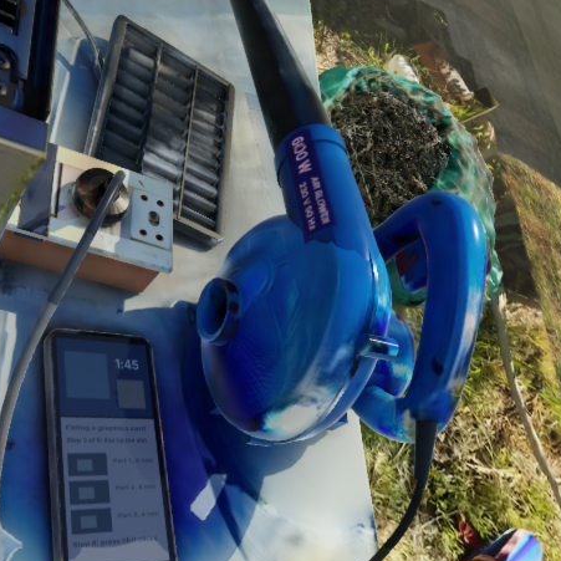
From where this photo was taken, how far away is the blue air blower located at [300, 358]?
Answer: 36 centimeters
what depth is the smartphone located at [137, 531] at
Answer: 37 centimeters
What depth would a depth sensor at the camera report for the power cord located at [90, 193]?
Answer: 41 centimeters
